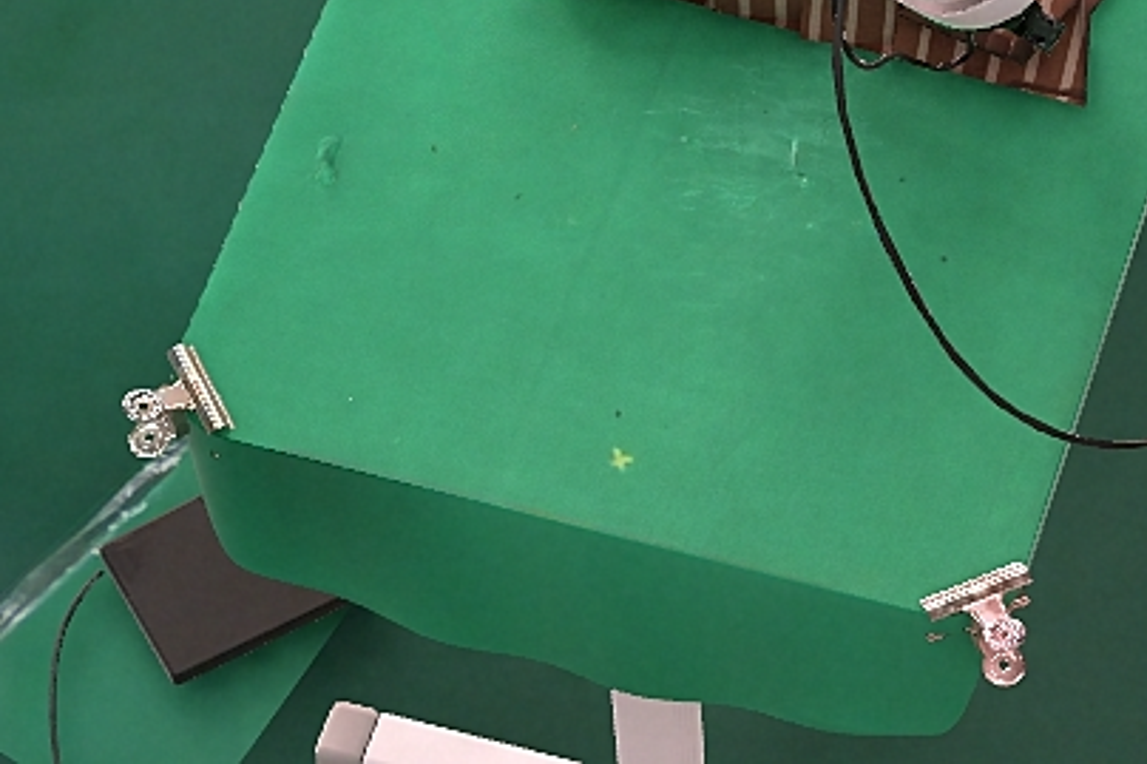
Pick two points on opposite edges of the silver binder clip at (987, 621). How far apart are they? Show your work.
Real size ≈ 7.5 cm
Edges: (971, 579), (1013, 684)
Size in the image = √((1013 − 971)² + (684 − 579)²) = 113 px
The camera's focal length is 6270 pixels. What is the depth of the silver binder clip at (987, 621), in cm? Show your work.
Distance from the camera = focal length × real size / size in the image = 6270 × 7.5 / 113 = 416.2 cm
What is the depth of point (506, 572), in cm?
425.1
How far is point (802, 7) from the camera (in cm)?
437.8
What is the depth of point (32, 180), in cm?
514.0
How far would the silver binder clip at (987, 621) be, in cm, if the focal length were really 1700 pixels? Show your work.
Distance from the camera = focal length × real size / size in the image = 1700 × 7.5 / 113 = 112.8 cm
